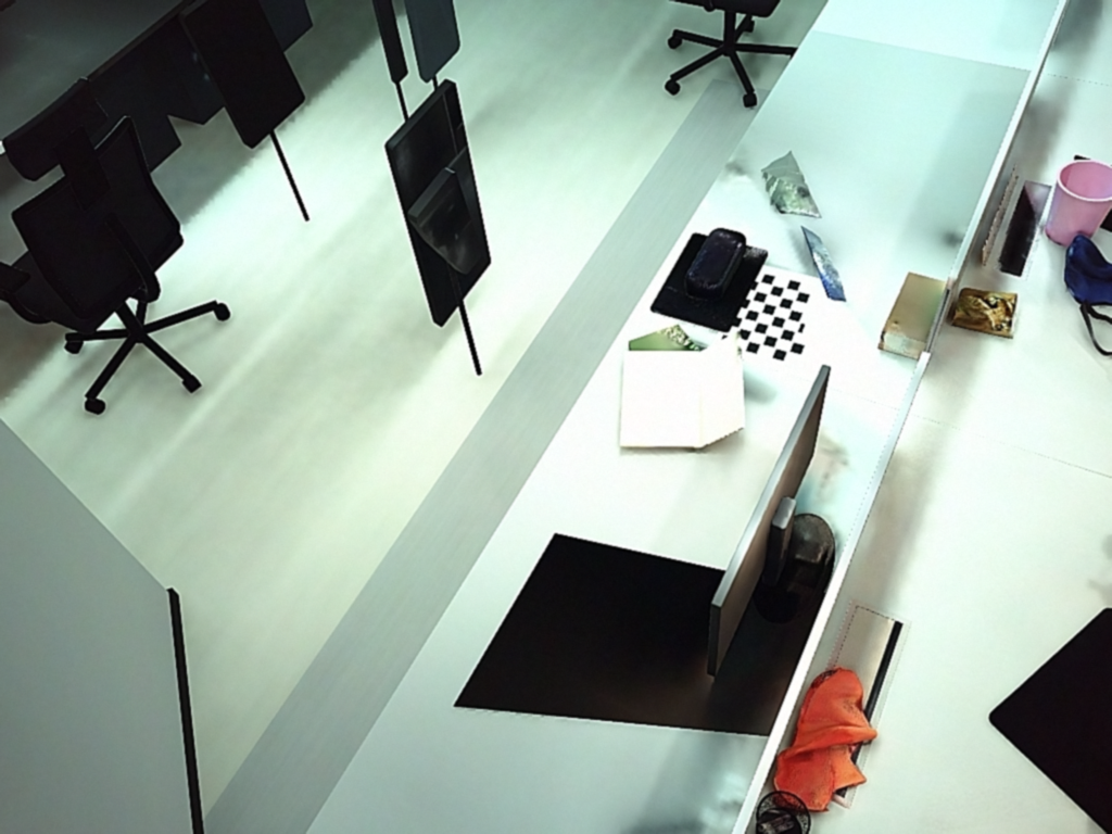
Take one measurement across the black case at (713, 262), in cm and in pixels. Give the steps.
Real size ≈ 10.8 cm
Edge pixels: (697, 254), (734, 274)
Size in the image = √((734 − 697)² + (274 − 254)²) = 42 px
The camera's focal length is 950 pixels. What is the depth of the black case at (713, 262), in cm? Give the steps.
Depth = focal length × real size / size in the image = 950 × 10.8 / 42 = 244.3 cm
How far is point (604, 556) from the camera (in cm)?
205.0
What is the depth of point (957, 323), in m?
2.33
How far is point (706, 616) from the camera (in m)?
1.95
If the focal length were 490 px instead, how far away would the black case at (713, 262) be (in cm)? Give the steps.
Depth = focal length × real size / size in the image = 490 × 10.8 / 42 = 126.0 cm
